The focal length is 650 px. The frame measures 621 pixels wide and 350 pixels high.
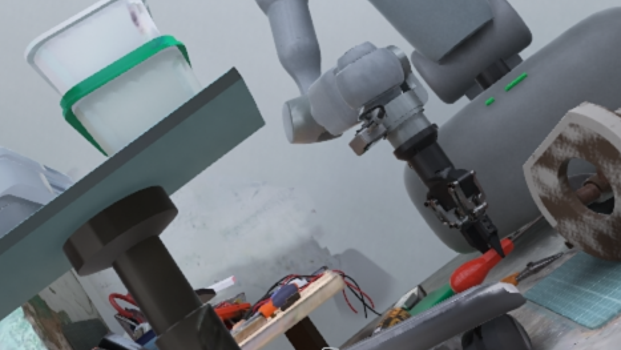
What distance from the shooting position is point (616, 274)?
2.239 ft

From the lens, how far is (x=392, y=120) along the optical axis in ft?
2.91

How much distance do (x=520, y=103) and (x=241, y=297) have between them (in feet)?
2.93

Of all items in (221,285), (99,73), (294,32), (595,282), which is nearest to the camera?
(99,73)

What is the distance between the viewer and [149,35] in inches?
24.97

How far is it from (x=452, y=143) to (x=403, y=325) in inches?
21.54

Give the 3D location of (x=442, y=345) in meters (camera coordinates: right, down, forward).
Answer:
(0.154, 0.198, 0.773)

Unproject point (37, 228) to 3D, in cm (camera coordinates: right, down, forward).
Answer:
(-24.0, 4.7, 57.3)

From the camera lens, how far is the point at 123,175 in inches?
23.41

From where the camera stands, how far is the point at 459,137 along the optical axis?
3.652ft

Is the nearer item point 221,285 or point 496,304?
point 496,304

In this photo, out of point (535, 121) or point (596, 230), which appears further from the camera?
point (535, 121)

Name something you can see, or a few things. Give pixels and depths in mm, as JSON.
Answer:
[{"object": "wheeled stand", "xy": [123, 216], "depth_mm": 633}, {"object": "orange handled pliers", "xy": [533, 269], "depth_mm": 938}, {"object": "long red handled screwdriver", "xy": [460, 280], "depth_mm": 844}]

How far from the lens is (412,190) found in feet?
4.04

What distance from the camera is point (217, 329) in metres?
0.66

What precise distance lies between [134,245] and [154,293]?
2.05 inches

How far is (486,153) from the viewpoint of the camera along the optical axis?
108.7 centimetres

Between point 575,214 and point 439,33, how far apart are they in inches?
23.99
